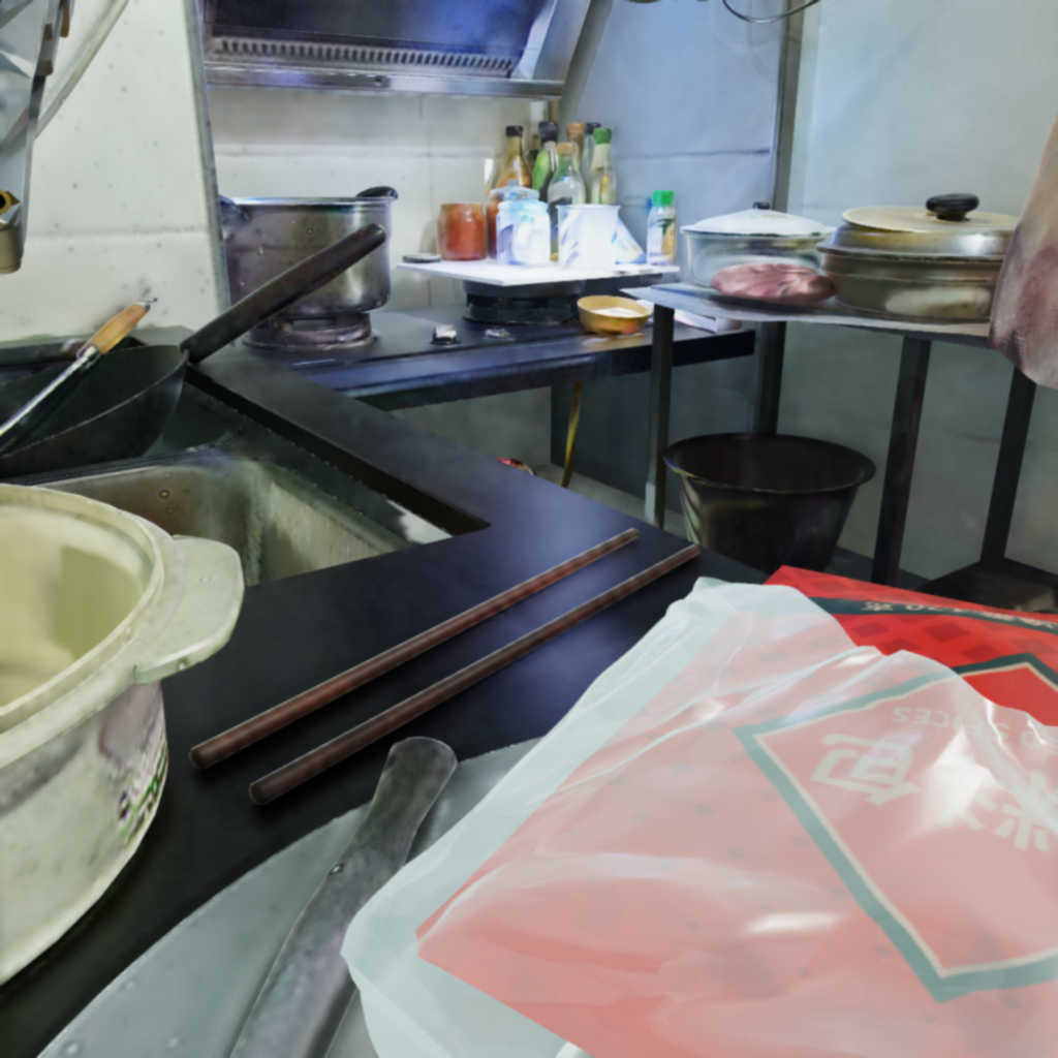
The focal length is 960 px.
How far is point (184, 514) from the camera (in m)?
0.739
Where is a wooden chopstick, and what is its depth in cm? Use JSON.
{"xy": [432, 696], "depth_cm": 31.3}
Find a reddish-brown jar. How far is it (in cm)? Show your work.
Location: (456, 245)
Edge pixels: (461, 202), (461, 261)
Span in pixels = 261 - 202 = 59 px
Actual span ≈ 10.7 cm
Depth = focal length * actual span / span in pixels = 960 * 10.7 / 59 = 174.1 cm
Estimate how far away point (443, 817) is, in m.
0.259
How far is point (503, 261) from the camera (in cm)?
175.5
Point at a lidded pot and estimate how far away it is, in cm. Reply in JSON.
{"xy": [756, 219], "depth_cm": 136.7}
